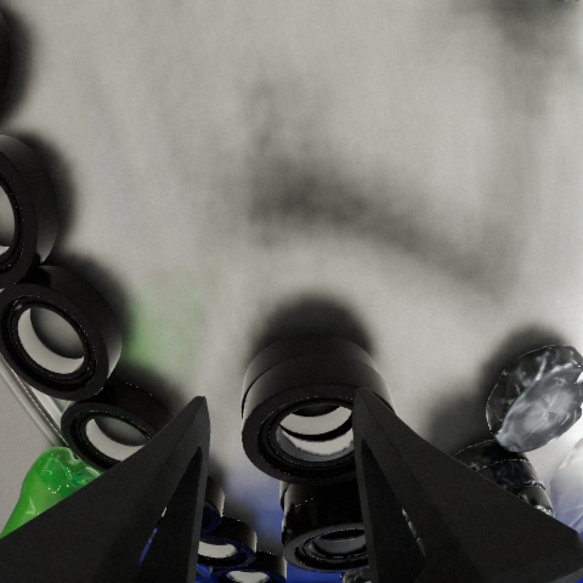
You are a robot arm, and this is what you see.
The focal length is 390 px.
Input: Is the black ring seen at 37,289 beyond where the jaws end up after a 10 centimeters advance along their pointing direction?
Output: no
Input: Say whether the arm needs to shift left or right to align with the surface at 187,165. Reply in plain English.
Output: Relative to my fingers, the surface at 187,165 is on my left.
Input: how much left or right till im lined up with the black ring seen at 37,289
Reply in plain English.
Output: The off-center distance of the black ring seen at 37,289 from the gripper centerline is 11.2 centimeters left.
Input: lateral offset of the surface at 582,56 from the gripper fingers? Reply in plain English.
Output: To be in line with the surface at 582,56, the fingertips should slide 14.2 centimeters right.
